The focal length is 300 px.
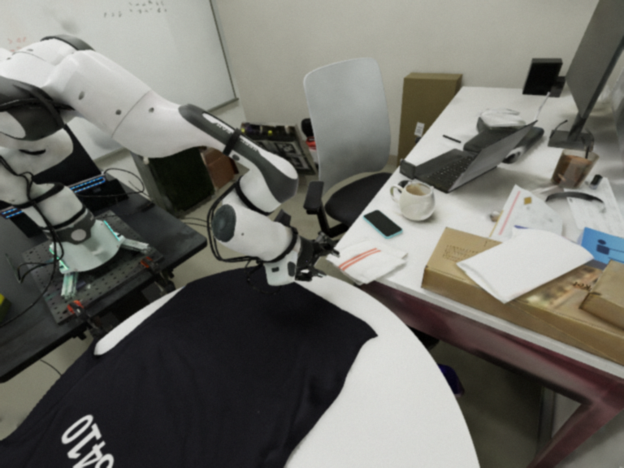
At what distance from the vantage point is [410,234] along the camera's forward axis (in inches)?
37.79

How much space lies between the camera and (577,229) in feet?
2.935

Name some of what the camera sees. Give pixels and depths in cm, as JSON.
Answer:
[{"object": "white folded cloth", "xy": [358, 264], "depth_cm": 84.7}, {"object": "cream mug", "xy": [415, 201], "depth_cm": 95.0}, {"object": "desk chair", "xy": [334, 93], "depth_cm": 138.7}, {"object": "laptop", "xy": [450, 173], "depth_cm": 118.3}, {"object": "white paper", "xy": [493, 273], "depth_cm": 67.7}]

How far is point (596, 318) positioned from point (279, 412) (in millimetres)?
662

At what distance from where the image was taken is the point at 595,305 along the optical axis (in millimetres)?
586

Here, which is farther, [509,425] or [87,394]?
[509,425]

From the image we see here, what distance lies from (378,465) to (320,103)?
129.6 cm

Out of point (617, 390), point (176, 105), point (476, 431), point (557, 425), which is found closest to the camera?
point (176, 105)

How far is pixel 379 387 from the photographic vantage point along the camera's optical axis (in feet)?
2.011

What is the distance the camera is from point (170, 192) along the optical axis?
7.719ft

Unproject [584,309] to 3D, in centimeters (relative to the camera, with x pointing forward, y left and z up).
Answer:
(60.5, -55.5, -15.3)

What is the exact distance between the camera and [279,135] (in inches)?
95.49

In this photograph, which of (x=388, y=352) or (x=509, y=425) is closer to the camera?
(x=388, y=352)

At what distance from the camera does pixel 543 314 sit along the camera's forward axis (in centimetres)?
62.8

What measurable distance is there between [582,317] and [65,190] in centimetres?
124.2

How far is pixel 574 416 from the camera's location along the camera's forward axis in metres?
0.770

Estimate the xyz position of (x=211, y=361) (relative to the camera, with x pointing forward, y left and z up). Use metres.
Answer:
(0.693, 0.234, -0.299)

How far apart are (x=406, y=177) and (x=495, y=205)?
342 mm
